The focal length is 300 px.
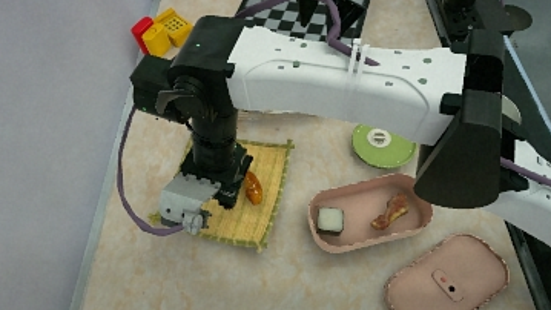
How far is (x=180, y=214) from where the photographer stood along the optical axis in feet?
1.15

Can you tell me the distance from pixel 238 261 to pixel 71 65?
47.7 centimetres

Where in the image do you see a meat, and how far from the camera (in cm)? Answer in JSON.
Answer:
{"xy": [386, 220], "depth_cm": 50.6}

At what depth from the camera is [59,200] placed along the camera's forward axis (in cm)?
49.1

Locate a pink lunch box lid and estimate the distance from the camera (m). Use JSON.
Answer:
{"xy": [462, 278], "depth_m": 0.469}

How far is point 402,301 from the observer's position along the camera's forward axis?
0.45m

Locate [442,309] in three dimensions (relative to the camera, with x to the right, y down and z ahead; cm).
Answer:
(24.1, 23.1, 44.6)

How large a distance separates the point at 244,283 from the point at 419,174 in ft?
1.09

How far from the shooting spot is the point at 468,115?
0.21 metres

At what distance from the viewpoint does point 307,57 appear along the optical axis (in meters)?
0.26

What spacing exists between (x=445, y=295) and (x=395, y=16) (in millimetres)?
644

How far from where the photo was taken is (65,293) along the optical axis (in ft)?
1.57

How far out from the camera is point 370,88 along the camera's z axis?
240mm

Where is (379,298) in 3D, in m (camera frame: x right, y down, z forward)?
(0.157, 0.225, 0.462)

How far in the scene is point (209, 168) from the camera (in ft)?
1.29

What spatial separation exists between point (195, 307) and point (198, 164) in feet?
0.80
